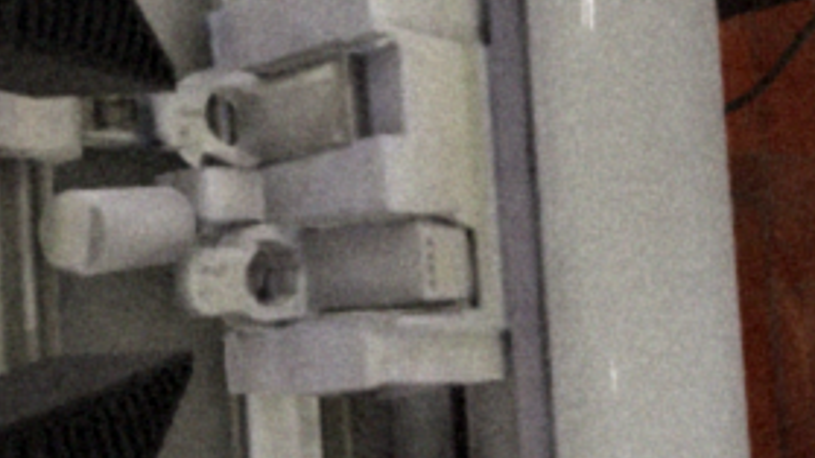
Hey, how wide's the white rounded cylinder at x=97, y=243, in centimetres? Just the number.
1.8
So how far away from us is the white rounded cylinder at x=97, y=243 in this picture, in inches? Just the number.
8.6
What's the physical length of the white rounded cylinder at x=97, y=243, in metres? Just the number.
0.034
